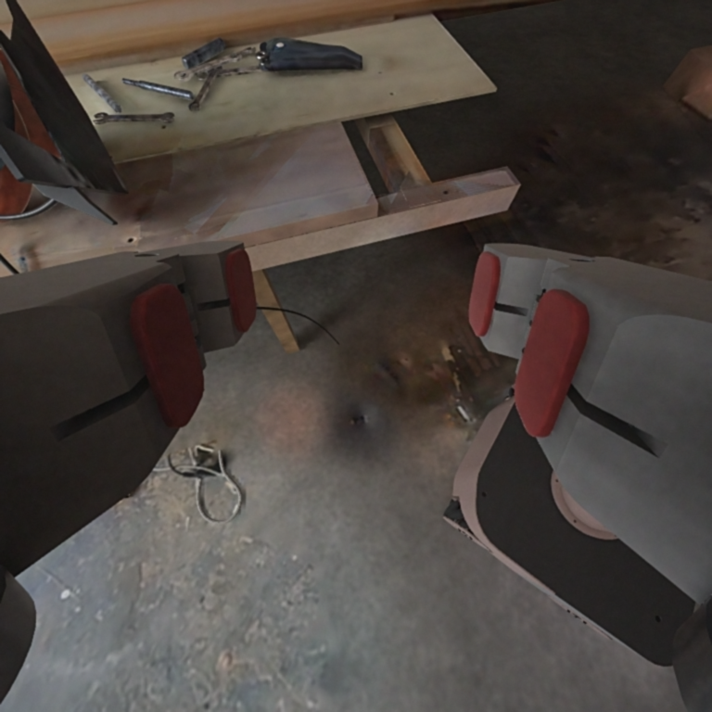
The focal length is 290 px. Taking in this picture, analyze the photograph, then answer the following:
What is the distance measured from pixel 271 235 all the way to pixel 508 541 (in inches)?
31.74

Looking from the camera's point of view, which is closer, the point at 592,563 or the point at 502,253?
the point at 502,253

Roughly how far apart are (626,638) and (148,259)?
101.7 cm

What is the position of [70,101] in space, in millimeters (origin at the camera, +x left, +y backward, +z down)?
(329, -340, -294)

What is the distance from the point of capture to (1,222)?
379mm

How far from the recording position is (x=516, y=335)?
103mm

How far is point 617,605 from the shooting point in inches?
24.87

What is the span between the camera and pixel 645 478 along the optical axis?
0.146ft

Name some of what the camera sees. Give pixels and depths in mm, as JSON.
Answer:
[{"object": "dark blue tool pouch", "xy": [282, 57], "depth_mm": 492}, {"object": "steel rod", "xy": [177, 93], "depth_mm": 478}, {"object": "orange circular saw", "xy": [38, 95], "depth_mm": 302}]

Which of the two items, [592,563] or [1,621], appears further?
[592,563]

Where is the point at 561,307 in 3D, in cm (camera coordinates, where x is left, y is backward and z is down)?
(-4.0, -5.7, -0.9)

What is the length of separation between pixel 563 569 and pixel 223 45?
4.183 ft

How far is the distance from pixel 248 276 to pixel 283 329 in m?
0.88

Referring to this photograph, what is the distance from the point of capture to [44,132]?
1.302 ft

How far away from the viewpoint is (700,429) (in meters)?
0.04

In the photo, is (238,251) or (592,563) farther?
(592,563)

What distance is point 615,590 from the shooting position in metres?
0.64

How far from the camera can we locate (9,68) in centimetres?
34.9
